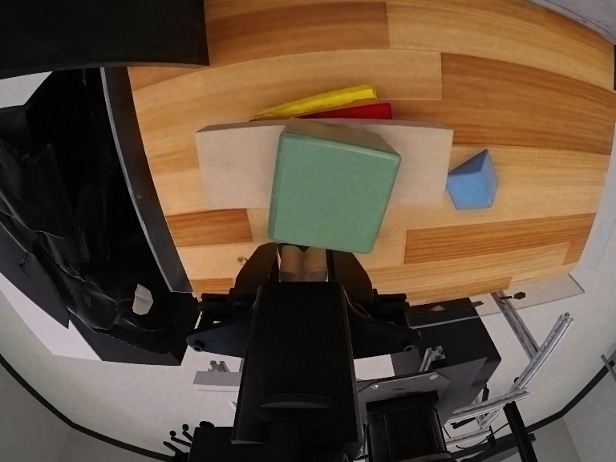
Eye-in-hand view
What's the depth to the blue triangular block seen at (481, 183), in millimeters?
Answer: 151 mm
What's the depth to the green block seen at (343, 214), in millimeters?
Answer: 69 mm
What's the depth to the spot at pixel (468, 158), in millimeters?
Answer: 163 mm
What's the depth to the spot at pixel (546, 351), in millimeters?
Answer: 322 mm
